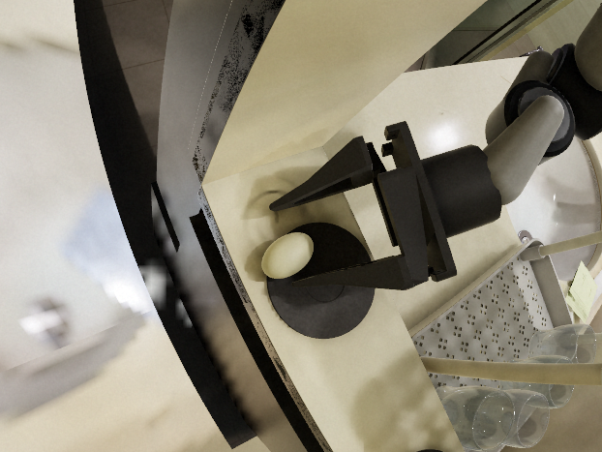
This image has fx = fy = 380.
Q: hey which is further back, the cream soap bar at x=290, y=262 or the yellow-green sachets at x=582, y=290
A: The yellow-green sachets
Q: Any idea how wide the cream soap bar at x=290, y=262 is in inches? No need to be exact.
A: Around 1 in
